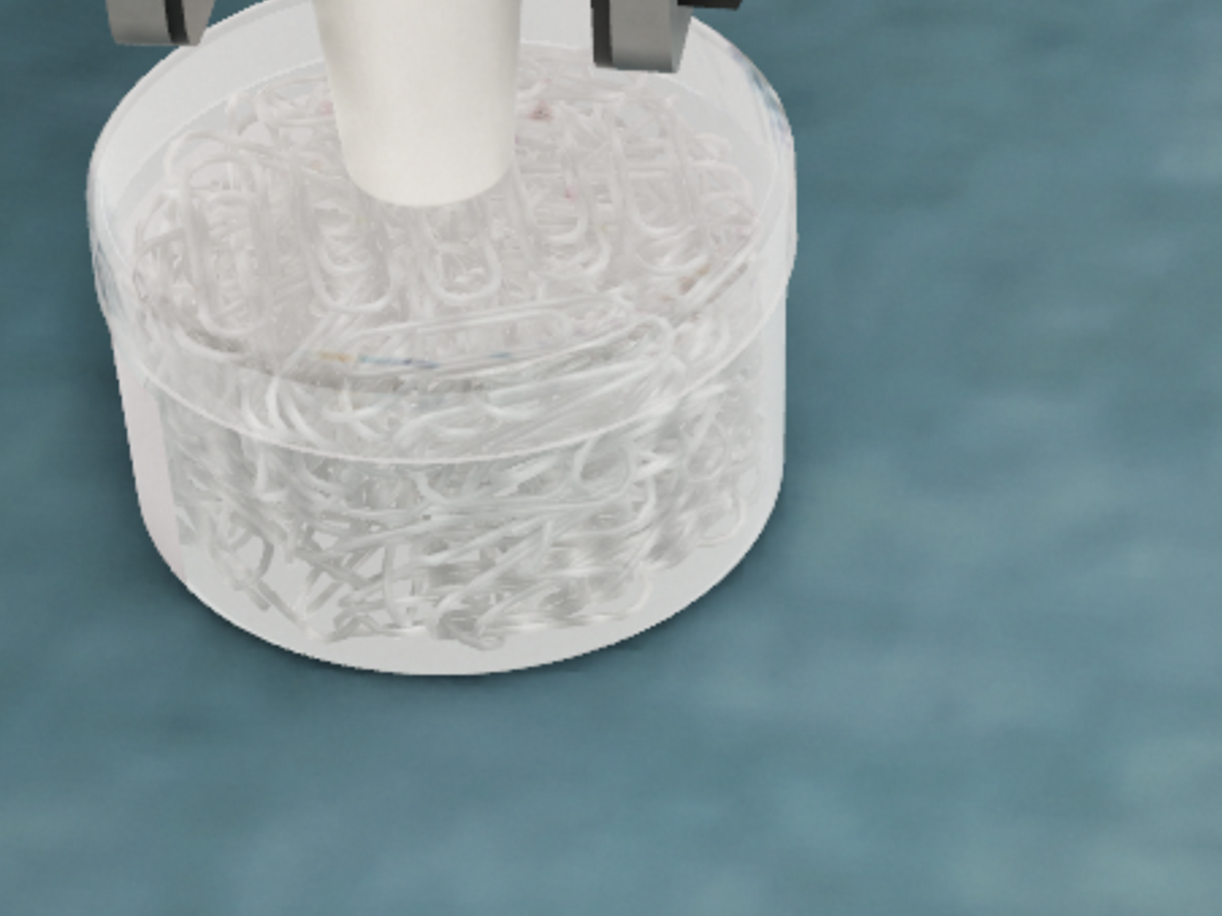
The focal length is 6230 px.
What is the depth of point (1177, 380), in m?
0.57
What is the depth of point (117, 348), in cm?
54.8
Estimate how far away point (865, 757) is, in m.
0.53
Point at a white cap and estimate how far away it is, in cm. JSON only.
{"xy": [434, 17], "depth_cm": 52.6}
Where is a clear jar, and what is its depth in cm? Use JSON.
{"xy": [372, 532], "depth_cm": 53.4}
